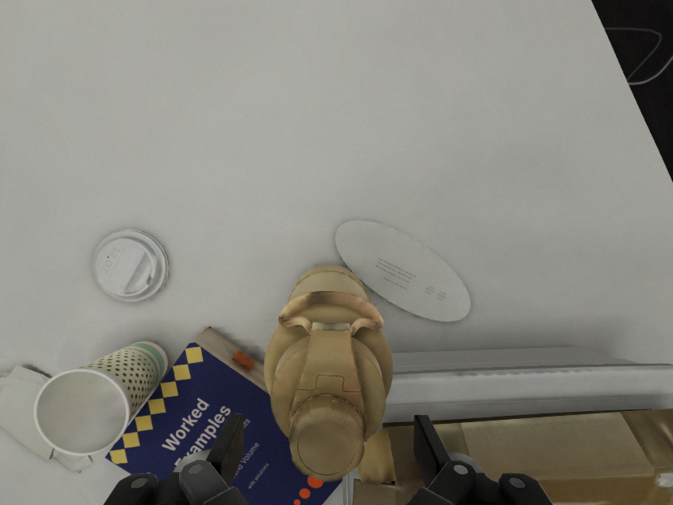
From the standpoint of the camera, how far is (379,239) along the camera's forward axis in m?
0.427

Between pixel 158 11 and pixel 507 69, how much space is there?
0.407 metres

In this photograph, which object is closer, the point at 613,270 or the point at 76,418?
the point at 76,418

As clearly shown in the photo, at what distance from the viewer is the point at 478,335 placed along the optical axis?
44.6 centimetres

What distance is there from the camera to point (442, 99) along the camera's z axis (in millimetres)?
413

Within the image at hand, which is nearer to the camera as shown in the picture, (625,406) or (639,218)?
(625,406)

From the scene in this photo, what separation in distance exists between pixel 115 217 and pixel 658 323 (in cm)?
68.9

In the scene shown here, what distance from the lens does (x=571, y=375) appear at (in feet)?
1.063

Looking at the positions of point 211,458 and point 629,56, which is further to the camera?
point 629,56

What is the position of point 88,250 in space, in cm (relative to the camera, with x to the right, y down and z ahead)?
(-30.4, -0.2, 42.2)

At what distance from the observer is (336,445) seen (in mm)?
179

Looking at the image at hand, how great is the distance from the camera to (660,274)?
1.453 feet

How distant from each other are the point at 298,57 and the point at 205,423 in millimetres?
438

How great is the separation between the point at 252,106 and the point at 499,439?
16.27 inches

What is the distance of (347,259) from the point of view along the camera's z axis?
0.425 metres

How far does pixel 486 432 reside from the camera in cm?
28.6

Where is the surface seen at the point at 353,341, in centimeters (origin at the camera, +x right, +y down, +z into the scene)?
(1.0, 5.4, 21.4)
